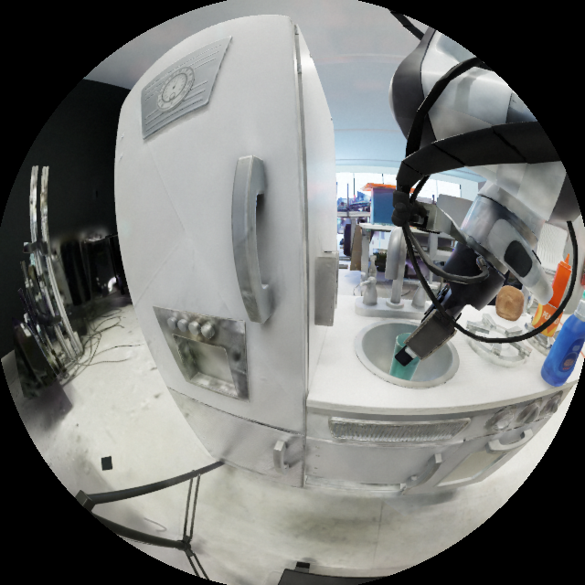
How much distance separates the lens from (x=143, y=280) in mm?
213

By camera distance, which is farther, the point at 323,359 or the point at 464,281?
the point at 323,359

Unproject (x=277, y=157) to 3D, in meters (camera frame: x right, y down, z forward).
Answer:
(-0.011, -0.096, 0.125)

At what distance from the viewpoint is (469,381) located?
174mm

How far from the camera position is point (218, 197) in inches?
5.83

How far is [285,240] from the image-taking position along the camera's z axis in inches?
5.76

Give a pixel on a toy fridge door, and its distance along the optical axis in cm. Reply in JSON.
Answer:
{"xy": [186, 291], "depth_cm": 19.4}

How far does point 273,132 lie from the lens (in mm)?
118

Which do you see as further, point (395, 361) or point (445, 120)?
point (395, 361)

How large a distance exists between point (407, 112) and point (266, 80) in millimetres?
111

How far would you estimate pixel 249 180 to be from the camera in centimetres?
11.5

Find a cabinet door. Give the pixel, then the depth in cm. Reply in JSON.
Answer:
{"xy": [379, 462], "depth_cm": 22.1}

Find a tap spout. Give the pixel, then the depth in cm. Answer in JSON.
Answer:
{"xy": [396, 272], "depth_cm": 26.4}

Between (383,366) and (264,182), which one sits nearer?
(264,182)

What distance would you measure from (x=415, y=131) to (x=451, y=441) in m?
0.360

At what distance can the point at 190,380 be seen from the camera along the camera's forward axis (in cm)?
25.5

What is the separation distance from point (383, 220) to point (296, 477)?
4.926 ft

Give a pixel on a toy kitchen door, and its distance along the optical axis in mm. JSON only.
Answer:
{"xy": [259, 445], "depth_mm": 280}

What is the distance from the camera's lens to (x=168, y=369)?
0.271 m

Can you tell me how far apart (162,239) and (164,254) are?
0.016 metres

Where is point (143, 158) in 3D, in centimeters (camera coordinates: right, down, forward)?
(-16.5, -14.9, 15.3)

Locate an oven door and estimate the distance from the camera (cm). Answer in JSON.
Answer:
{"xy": [452, 461], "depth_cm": 18.7}

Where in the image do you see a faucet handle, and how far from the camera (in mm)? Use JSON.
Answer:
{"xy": [370, 301], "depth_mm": 362}
